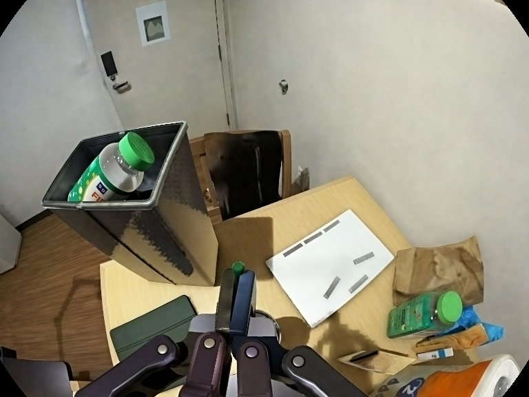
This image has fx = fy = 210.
<question>From the wrist camera view, how far is the white rectangular panel at (322, 273) from the fingertips?
(a) 42.3 cm
(b) 66.8 cm</question>
<answer>a</answer>
<question>The green bottle at (421, 324): how far in front of the fingers, along the direction the hand points?
(a) 3.5 cm
(b) 5.7 cm</question>
<answer>a</answer>
<question>For alignment with the green bottle at (421, 324), is a rightward move of the end effector required?
(a) Yes
(b) No</question>
<answer>a</answer>
<question>How far above or below the gripper's pointing line is the green bottle at (421, 324) in the wrist camera image?
(a) up 24.0 cm
(b) down 24.0 cm</question>
<answer>b</answer>
